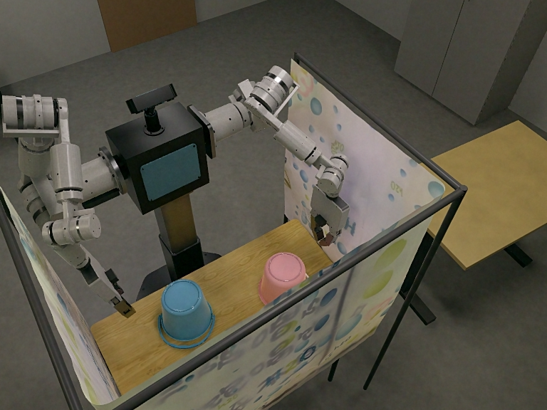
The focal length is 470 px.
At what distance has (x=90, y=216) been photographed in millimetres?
1206

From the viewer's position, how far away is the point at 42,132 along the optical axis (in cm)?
122.8

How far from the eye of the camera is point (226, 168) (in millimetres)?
3452

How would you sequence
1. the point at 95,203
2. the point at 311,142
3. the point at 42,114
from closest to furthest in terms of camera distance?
the point at 42,114, the point at 311,142, the point at 95,203

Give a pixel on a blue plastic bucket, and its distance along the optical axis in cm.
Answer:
(194, 314), 173.6 cm

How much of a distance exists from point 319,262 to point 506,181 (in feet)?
3.662

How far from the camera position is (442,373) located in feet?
8.237

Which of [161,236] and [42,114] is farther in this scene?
[161,236]

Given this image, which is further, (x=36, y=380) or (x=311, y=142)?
(x=36, y=380)

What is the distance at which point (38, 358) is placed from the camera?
8.250 ft

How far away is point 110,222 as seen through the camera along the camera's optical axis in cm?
311.0

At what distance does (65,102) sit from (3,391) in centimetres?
186.6

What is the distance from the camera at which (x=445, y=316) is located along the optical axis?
2725 mm

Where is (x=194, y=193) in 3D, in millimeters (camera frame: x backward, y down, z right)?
(-3290, -82, -548)

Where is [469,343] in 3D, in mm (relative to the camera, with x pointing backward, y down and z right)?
(-2622, 769, 1090)

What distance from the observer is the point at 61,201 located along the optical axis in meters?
1.210

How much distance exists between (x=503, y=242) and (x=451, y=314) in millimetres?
730

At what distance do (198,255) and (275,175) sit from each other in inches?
55.50
